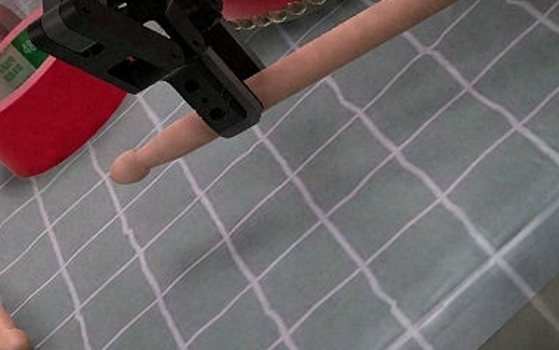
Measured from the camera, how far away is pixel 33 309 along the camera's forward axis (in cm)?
76.0

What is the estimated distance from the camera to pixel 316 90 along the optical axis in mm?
716

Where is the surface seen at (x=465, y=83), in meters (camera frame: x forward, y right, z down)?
(0.633, 0.074, -0.037)

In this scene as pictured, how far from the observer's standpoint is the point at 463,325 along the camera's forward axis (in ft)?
1.80

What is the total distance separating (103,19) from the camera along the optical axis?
1.875 feet

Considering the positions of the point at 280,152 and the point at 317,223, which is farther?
the point at 280,152

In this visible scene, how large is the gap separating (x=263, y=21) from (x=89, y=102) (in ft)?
0.42

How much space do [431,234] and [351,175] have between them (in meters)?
0.08

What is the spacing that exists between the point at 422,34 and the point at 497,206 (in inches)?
5.72

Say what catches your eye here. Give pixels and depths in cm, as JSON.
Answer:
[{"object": "wooden drumstick", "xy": [418, 2], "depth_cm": 59.6}]

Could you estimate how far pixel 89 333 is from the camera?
70.4 centimetres

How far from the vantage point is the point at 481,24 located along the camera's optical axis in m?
0.66

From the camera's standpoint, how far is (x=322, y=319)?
1.912 ft

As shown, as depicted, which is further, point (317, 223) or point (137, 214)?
point (137, 214)

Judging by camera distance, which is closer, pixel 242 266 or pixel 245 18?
pixel 242 266

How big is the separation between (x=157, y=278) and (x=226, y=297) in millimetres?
62

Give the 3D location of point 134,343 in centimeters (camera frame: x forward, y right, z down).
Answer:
(66.7, -6.1, 7.1)

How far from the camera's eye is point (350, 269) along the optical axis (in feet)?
1.96
